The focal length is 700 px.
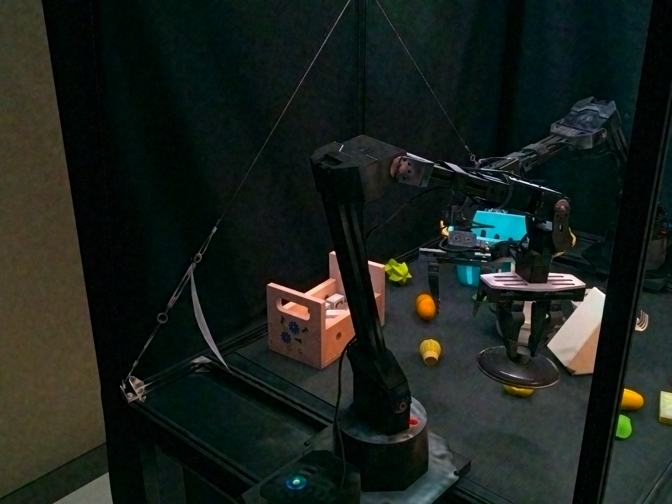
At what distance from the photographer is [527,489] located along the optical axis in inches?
37.31

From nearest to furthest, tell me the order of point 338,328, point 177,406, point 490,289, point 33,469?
point 490,289, point 177,406, point 338,328, point 33,469

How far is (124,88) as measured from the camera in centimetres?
101.2

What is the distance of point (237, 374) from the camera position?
3.887 ft

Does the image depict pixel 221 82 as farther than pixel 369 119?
No

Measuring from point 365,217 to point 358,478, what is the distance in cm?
72.9

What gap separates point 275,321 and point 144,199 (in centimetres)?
33.2

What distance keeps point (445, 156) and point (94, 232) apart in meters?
0.952

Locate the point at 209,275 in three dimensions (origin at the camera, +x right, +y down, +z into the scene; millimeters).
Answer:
(-223, 42, 1228)

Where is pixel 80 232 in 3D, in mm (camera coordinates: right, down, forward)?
(-373, -29, 1016)

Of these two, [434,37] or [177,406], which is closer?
[177,406]

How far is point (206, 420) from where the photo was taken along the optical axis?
109.7 centimetres

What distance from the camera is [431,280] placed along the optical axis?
1.248 m

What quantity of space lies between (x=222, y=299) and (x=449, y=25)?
0.828m

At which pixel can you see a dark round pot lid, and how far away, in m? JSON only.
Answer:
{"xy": [512, 374], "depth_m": 0.992}

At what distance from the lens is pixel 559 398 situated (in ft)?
3.767

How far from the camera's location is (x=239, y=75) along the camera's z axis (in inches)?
45.94

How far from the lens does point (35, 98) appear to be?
5.505ft
